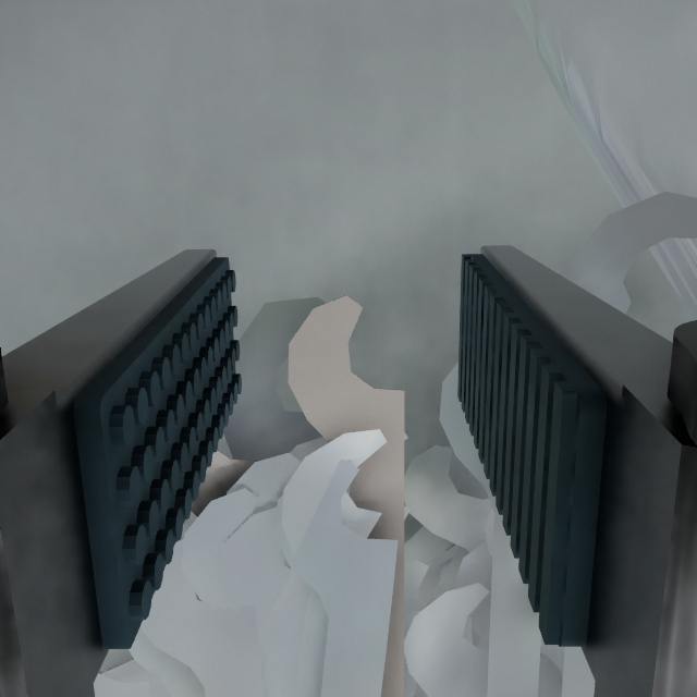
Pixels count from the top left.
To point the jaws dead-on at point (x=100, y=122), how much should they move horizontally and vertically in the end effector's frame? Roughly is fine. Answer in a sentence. The alignment correction needed for point (x=100, y=122) in the tool frame is 0.08 metres left and 0.03 metres up.
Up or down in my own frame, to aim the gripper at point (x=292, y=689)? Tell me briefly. It's down.
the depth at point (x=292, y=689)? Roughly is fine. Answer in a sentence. From the viewpoint of this photo, point (x=292, y=689) is 0.16 metres away.
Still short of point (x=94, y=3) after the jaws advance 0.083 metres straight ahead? yes
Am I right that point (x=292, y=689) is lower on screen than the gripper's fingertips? Yes.
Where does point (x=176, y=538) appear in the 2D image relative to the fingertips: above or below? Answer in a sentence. Point (x=176, y=538) appears below the fingertips in the 2D image.
